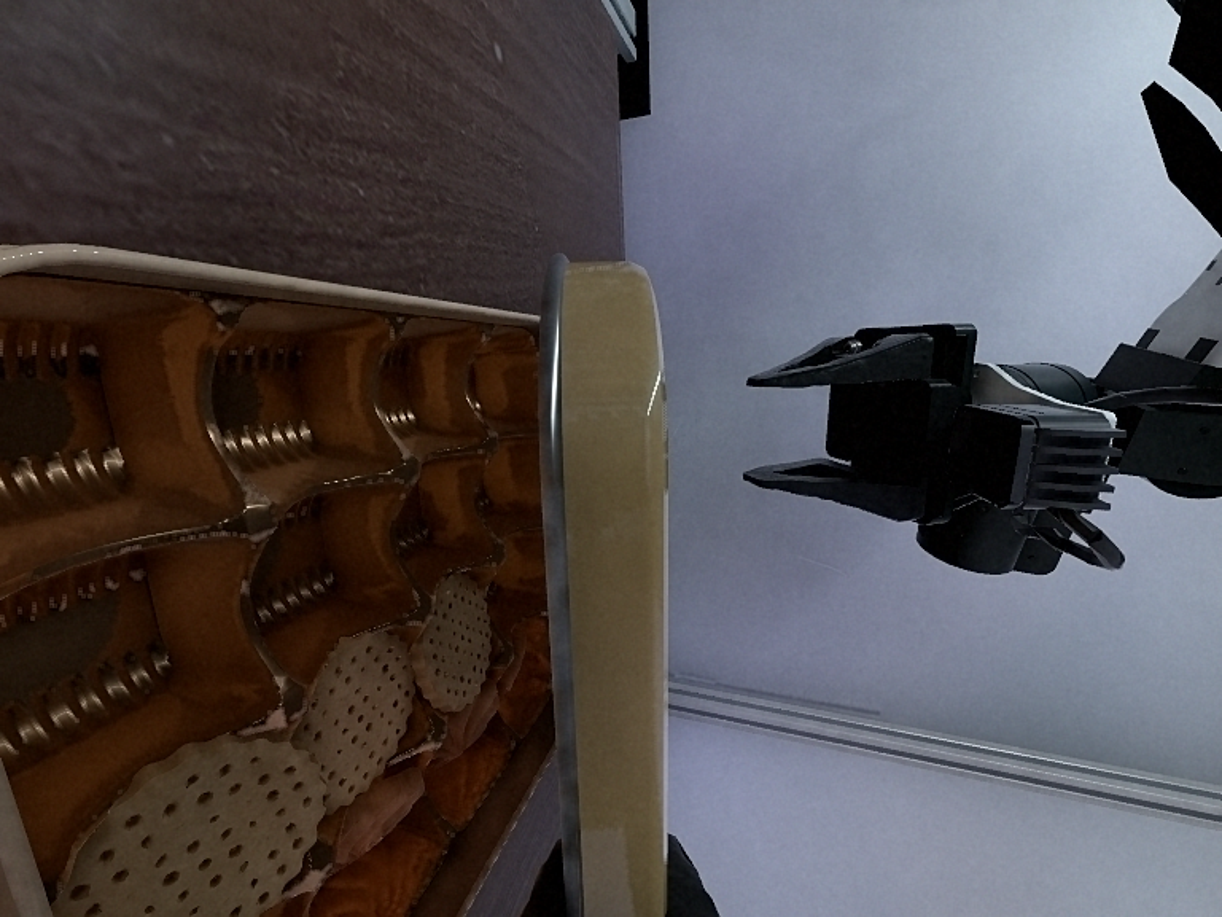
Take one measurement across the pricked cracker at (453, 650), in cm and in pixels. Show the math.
True span ≈ 4.5 cm
Endpoints: (431, 702), (479, 589)
Apparent span = √((479 − 431)² + (702 − 589)²) = 123 px
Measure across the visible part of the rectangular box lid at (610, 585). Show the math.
True span ≈ 1.2 cm
Endpoints: (547, 585), (668, 585)
Apparent span = 668 − 547 = 121 px
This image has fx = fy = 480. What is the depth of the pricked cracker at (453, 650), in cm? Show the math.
Depth = focal length × true span ÷ apparent span = 480 × 4.5 ÷ 123 = 17.6 cm
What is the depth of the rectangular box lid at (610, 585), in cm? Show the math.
Depth = focal length × true span ÷ apparent span = 480 × 1.2 ÷ 121 = 4.8 cm
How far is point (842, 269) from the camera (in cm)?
46.8
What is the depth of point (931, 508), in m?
0.25
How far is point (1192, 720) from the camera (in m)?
0.48
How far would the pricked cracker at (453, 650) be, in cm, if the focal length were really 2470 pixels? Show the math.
Depth = focal length × true span ÷ apparent span = 2470 × 4.5 ÷ 123 = 90.4 cm
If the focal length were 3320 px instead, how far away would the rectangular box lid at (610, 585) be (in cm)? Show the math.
Depth = focal length × true span ÷ apparent span = 3320 × 1.2 ÷ 121 = 32.9 cm
